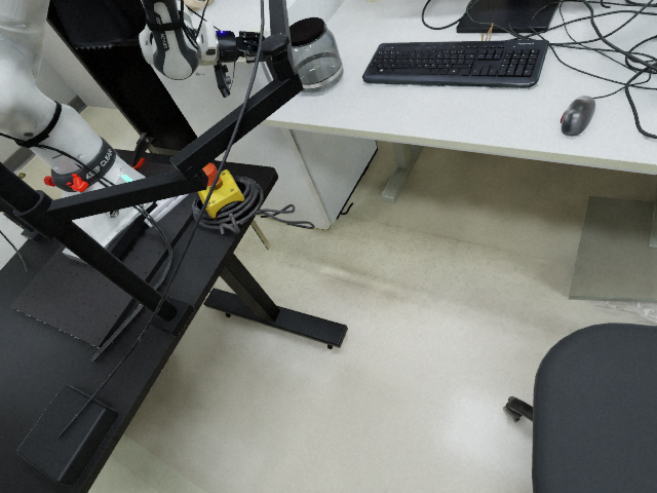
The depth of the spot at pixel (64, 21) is 203 cm.
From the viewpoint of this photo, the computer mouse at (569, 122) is 87 cm away.
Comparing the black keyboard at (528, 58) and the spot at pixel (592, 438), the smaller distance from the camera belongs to the spot at pixel (592, 438).
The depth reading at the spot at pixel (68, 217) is 56 cm.
